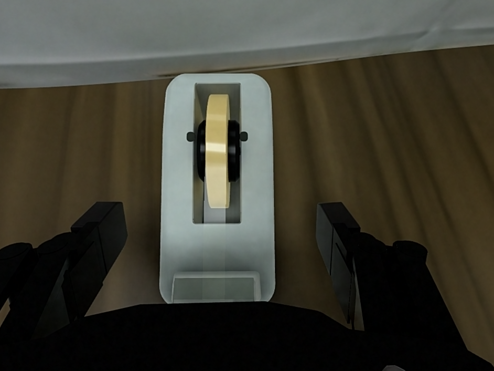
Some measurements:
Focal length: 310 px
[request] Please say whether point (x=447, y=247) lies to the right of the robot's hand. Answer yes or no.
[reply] yes
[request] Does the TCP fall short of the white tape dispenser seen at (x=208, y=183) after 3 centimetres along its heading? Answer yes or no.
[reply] no
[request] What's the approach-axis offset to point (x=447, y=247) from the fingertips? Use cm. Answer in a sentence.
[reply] The remaining forward travel before the fingers are even with point (x=447, y=247) is 4.5 centimetres.
